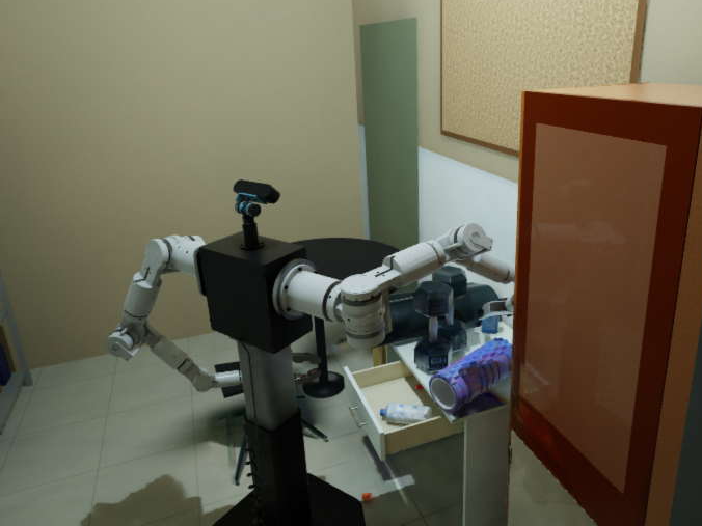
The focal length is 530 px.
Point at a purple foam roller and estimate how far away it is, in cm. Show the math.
Location: (487, 371)
Endpoints: (462, 357), (485, 391)
Size in the image = sqrt((485 - 462)^2 + (391 - 357)^2) = 41 px
Actual size: about 13.5 cm
Depth = focal length * actual size / size in the image = 530 * 13.5 / 41 = 174.5 cm
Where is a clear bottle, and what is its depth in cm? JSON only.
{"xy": [405, 417], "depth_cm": 187.3}
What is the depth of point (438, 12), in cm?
248.1
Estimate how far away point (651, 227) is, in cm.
97.1
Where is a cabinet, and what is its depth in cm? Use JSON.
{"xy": [610, 199], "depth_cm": 105.9}
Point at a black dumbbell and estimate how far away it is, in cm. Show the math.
Location: (429, 354)
Endpoints: (433, 280), (433, 372)
Size in the image = 372 - 280 = 92 px
Actual size: about 33.9 cm
Depth = focal length * actual size / size in the image = 530 * 33.9 / 92 = 195.3 cm
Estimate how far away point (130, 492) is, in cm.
248.9
